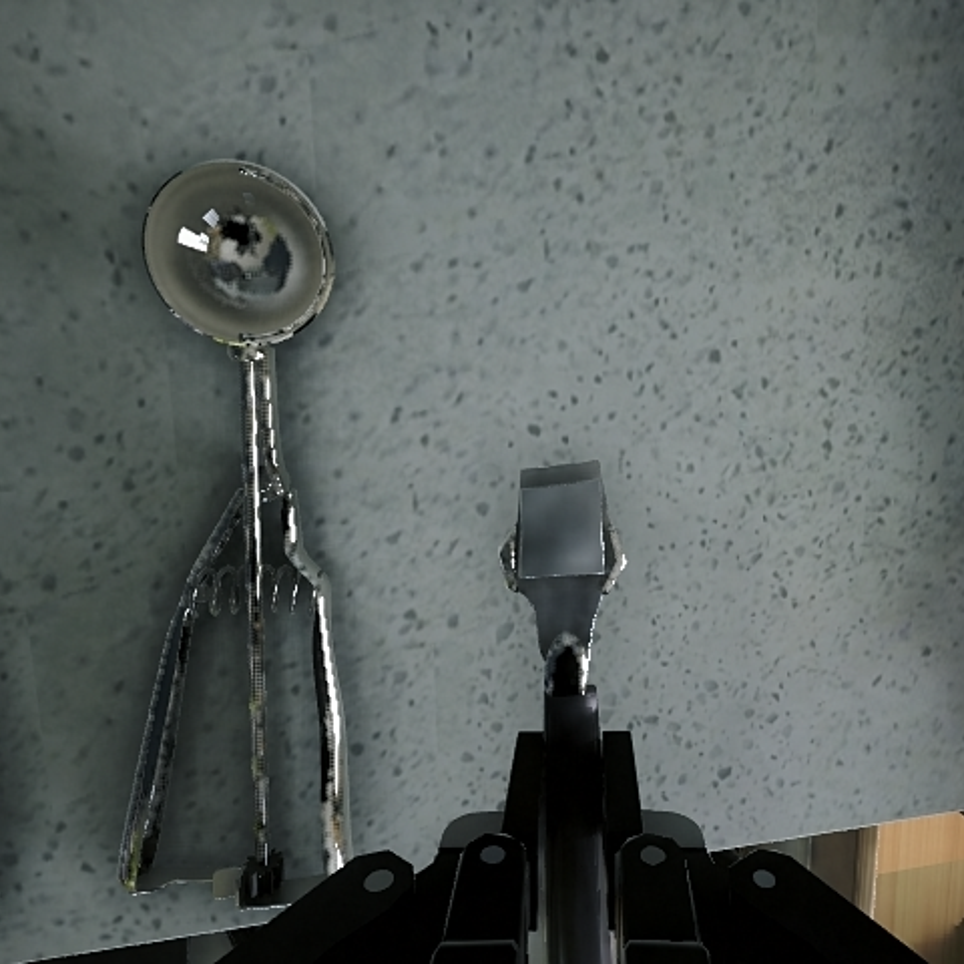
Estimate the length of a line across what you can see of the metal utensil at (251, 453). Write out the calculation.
Real size ≈ 20.3 cm
Endpoints: (233, 897), (263, 167)
Size in pixels = √((263 − 233)² + (897 − 167)²) = 731 px
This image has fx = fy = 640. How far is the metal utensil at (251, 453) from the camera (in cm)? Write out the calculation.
Distance = focal length × real size ÷ size in pixels = 640 × 20.3 ÷ 731 = 17.8 cm
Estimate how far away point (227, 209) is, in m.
0.162
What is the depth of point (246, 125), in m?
0.171
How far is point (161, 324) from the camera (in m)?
0.173
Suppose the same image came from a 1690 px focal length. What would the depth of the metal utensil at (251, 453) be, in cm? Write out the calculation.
Distance = focal length × real size ÷ size in pixels = 1690 × 20.3 ÷ 731 = 46.9 cm
